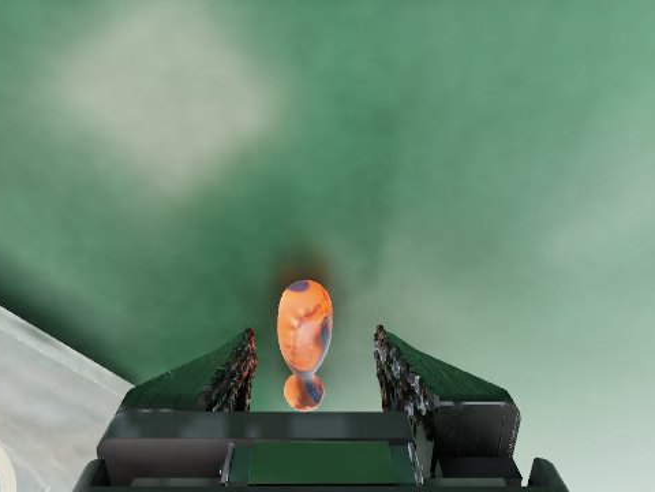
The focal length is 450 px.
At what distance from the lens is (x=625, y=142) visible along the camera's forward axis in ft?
0.480

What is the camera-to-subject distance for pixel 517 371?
0.793ft

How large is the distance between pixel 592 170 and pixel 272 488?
0.138m

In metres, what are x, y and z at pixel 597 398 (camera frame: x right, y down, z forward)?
(0.155, 0.087, 0.266)

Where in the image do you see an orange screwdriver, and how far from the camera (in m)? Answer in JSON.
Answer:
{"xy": [302, 316], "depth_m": 0.170}

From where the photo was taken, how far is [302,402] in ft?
0.723

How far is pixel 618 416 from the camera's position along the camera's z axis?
11.16 inches

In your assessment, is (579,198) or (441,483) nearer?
(441,483)

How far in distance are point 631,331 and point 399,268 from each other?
0.409 ft

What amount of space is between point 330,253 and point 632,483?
360 millimetres

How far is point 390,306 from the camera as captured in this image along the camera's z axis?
0.200m

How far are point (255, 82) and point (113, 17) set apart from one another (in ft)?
0.126

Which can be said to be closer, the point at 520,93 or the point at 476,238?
the point at 520,93

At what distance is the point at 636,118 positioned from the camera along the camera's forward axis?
0.140 m

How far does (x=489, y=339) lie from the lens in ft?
0.723

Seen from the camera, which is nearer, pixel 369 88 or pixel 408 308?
pixel 369 88

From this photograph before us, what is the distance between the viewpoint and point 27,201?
152 mm

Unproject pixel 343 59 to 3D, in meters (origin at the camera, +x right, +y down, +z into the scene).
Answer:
(0.004, -0.051, 0.124)
